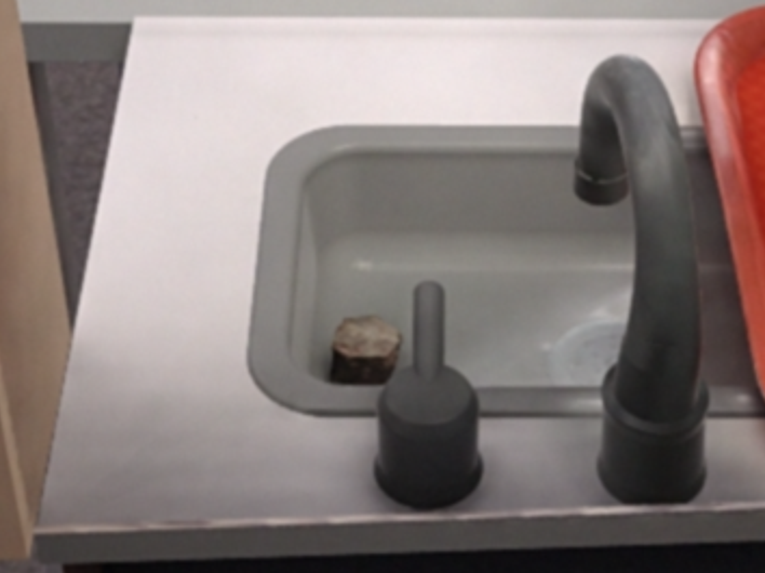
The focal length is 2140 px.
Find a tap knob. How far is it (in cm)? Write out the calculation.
Position in the image: (413, 411)
Opposite edges: (428, 281), (428, 510)
Apparent size = 510 - 281 = 229 px
Actual size ~ 8.6 cm
Distance = focal length * actual size / apparent size = 2140 * 8.6 / 229 = 80.4 cm
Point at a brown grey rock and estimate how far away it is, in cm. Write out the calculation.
Position in the image: (353, 355)
Opposite edges: (333, 350), (399, 350)
Apparent size = 399 - 333 = 66 px
Actual size ~ 2.8 cm
Distance = focal length * actual size / apparent size = 2140 * 2.8 / 66 = 90.8 cm
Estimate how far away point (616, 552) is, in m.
0.854
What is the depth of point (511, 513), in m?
0.796
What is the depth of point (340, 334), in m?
0.924
